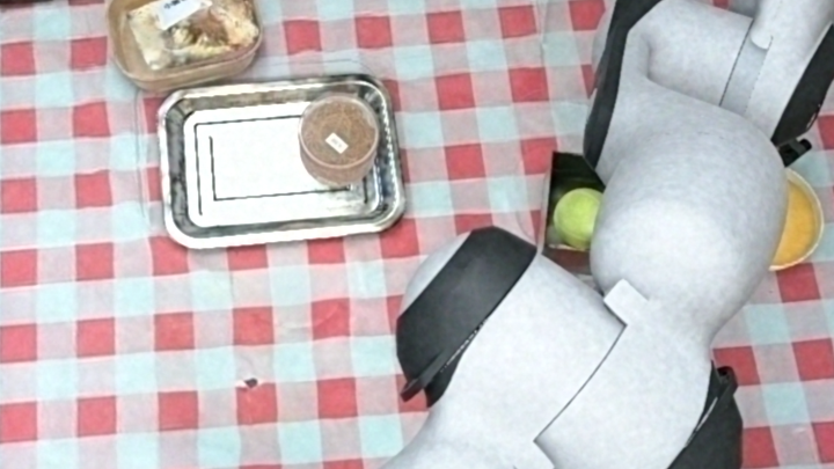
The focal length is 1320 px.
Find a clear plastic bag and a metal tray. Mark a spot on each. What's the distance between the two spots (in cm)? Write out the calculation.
Clear plastic bag: pixel (231, 36), depth ≈ 143.4 cm
Metal tray: pixel (212, 147), depth ≈ 143.9 cm
Difference in the image plane ≈ 12.2 cm
Depth difference = 143.9 - 143.4 = 0.5 cm
Total distance = sqrt(difference in the image plane^2 + depth difference^2) = sqrt(12.2^2 + 0.5^2) = 12.2 cm
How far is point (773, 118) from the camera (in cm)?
102.0
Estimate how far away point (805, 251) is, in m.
1.333
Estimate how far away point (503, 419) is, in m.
0.750
